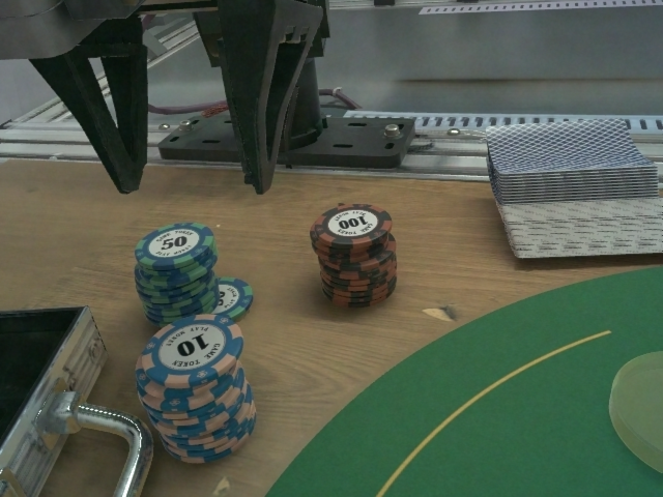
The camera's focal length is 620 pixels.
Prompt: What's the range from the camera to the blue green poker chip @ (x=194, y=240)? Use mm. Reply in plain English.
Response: Looking through the camera, the blue green poker chip @ (x=194, y=240) is about 312 mm away.

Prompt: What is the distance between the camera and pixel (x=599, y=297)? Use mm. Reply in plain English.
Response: Along the camera's viewing axis, pixel (x=599, y=297) is 299 mm out.

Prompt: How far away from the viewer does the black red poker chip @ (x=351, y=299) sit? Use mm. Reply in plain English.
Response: The z-distance from the camera to the black red poker chip @ (x=351, y=299) is 312 mm.

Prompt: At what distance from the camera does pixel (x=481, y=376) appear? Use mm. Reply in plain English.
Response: Looking through the camera, pixel (x=481, y=376) is about 264 mm away.

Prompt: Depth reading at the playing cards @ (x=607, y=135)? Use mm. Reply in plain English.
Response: The z-distance from the camera to the playing cards @ (x=607, y=135) is 367 mm.

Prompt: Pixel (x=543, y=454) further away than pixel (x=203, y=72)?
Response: no

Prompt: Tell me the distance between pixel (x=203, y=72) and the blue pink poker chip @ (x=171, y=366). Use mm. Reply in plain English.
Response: distance from pixel (x=203, y=72) to the blue pink poker chip @ (x=171, y=366) is roughly 544 mm

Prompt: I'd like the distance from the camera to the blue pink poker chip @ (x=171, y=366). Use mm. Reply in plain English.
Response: The blue pink poker chip @ (x=171, y=366) lies at roughly 236 mm from the camera.

